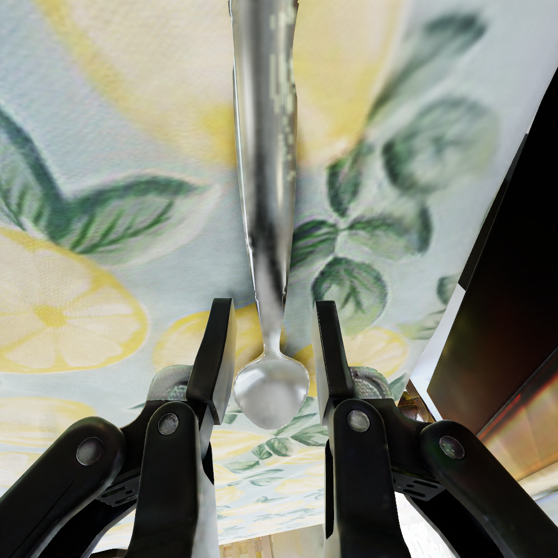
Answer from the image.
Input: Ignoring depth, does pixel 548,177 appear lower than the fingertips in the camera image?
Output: No.
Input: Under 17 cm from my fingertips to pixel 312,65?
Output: Yes.
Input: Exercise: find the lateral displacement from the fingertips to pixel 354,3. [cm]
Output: Roughly 1.7 cm right.
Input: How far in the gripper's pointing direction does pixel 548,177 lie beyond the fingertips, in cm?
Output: Roughly 5.6 cm ahead of the tips.
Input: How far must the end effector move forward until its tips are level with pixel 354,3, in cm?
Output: I'd say 1.0 cm.
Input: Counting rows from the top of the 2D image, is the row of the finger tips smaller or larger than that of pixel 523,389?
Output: The row number is smaller for the finger tips.
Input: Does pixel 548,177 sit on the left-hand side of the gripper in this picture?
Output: No.
